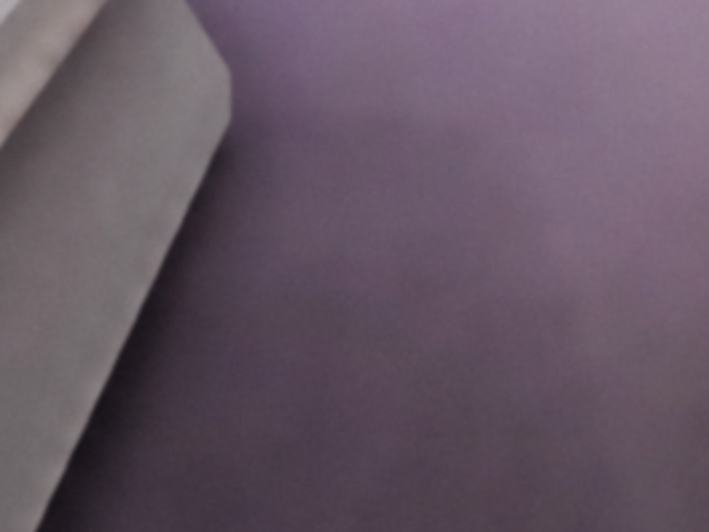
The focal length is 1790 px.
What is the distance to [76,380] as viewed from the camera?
0.077 metres

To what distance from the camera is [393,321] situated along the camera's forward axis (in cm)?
9.7

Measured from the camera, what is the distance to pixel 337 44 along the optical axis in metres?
0.114

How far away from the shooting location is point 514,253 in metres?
0.100

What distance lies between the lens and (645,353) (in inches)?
3.74

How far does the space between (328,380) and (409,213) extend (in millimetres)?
13

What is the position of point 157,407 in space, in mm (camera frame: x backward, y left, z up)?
(-94, 10, -7)

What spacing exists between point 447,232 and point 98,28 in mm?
23

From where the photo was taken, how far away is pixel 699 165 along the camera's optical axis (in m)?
0.105

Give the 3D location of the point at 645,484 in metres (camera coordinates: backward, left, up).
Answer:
(-0.089, -0.015, -0.011)

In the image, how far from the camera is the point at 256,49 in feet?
0.372

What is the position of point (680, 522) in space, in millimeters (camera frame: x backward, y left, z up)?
(-87, -16, -13)

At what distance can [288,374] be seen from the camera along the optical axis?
9.5cm

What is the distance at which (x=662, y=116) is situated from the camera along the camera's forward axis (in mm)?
108

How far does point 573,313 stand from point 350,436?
15mm

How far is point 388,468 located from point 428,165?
22 millimetres
